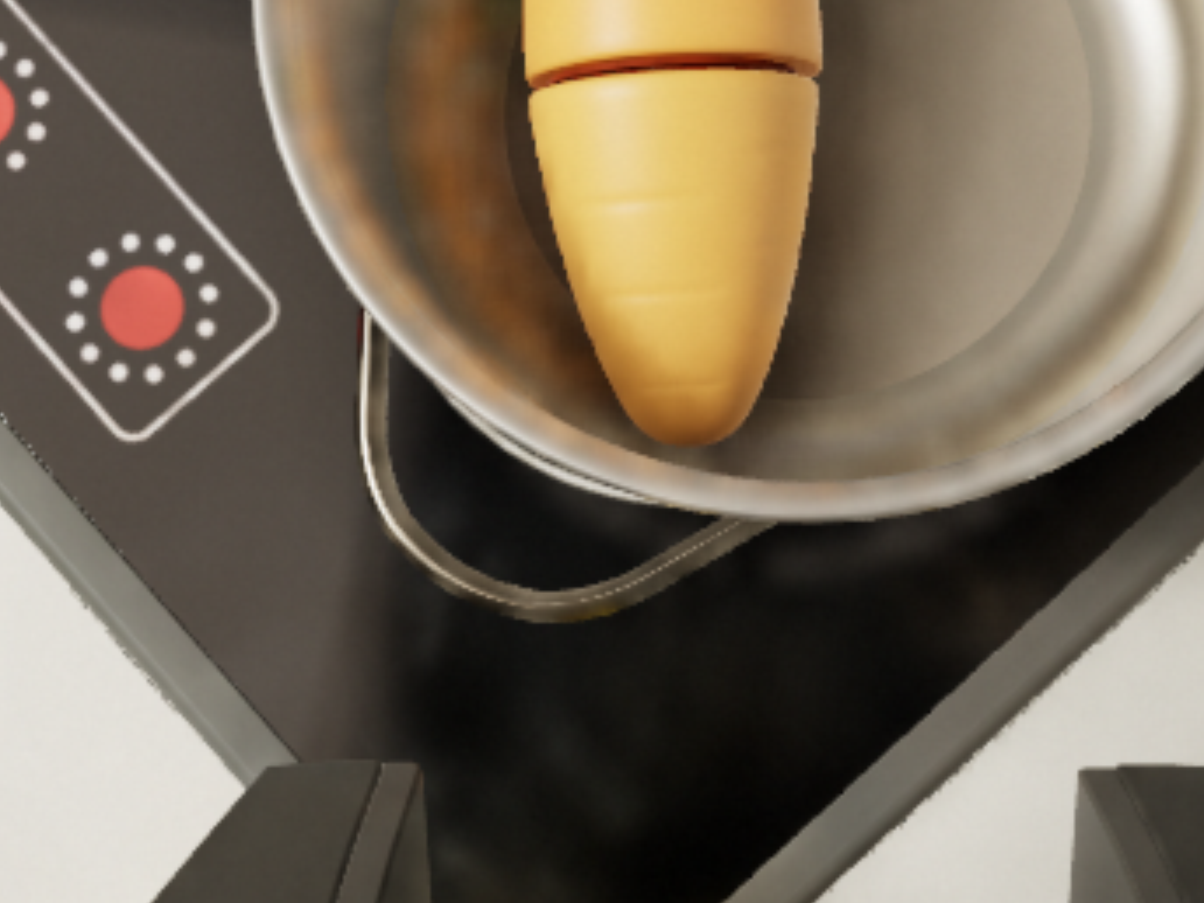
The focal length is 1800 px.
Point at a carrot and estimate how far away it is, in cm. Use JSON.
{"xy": [694, 341], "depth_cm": 21.7}
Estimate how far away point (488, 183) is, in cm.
24.7
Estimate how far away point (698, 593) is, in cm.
24.2
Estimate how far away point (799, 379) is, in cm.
24.4
